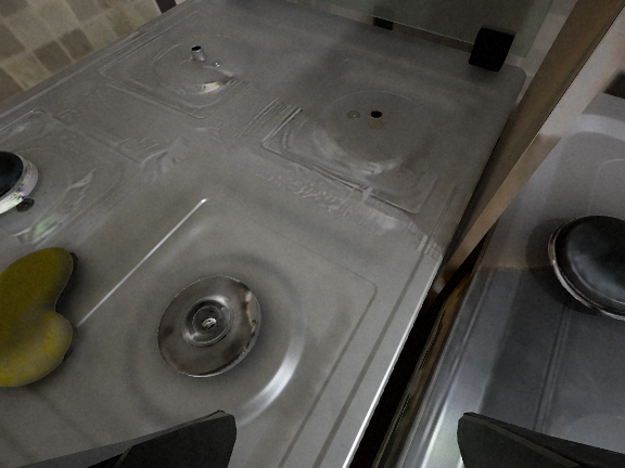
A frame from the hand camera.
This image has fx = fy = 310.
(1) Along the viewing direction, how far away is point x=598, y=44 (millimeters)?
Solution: 97mm
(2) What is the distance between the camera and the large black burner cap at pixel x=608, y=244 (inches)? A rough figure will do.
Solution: 8in
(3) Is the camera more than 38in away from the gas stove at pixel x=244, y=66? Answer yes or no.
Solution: no
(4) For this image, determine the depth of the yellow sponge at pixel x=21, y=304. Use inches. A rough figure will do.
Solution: 10in
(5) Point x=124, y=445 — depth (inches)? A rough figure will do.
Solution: 3in
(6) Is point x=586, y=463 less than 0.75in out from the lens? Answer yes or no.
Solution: no
